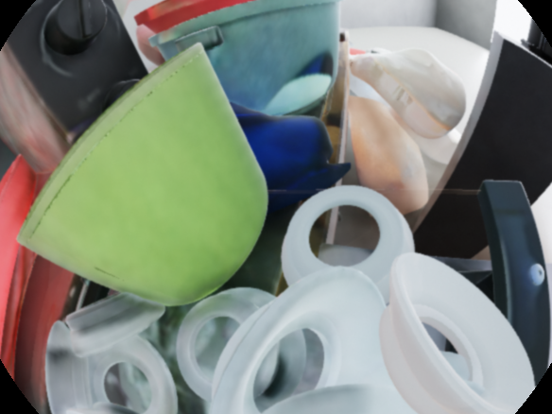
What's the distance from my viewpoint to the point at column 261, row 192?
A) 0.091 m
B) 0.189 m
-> A) 0.091 m
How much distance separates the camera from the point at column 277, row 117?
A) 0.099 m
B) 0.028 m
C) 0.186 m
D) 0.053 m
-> C) 0.186 m
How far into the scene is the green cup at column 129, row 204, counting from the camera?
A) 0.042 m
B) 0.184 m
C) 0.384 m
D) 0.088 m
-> A) 0.042 m
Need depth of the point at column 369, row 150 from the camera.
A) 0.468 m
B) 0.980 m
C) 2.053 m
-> A) 0.468 m
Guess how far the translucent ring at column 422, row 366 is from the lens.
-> 0.019 m
